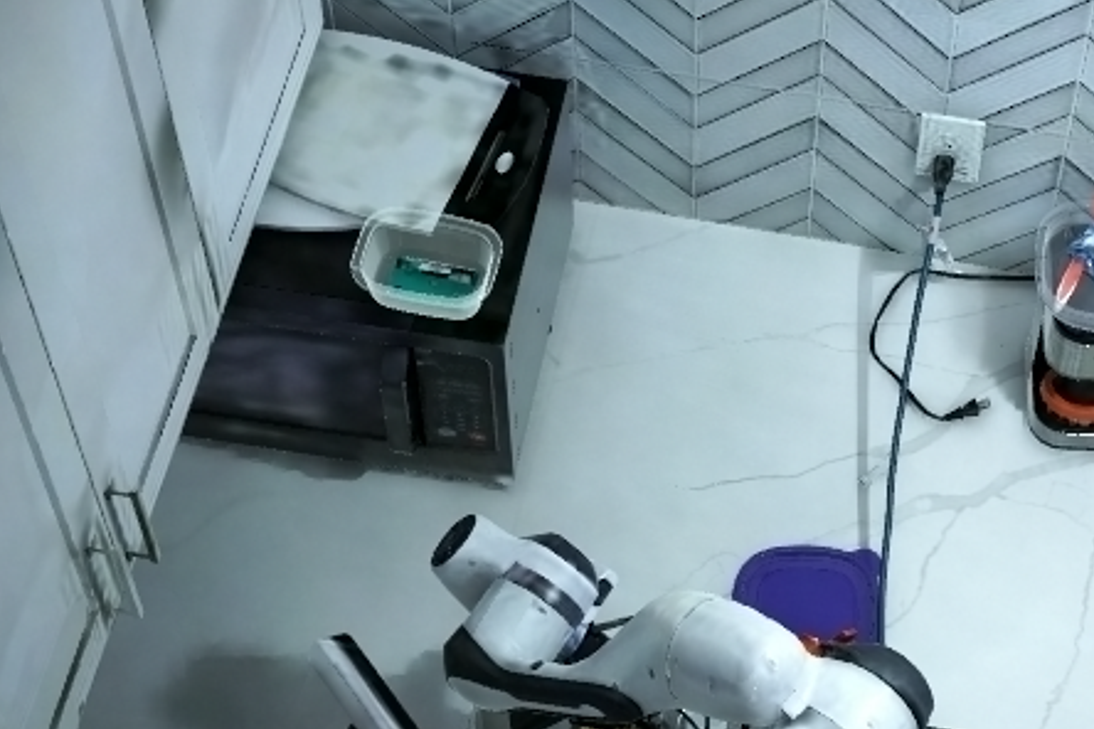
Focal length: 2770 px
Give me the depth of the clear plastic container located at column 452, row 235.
Estimated at 3.07 meters.

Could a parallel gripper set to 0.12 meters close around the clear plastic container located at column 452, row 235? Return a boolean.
false

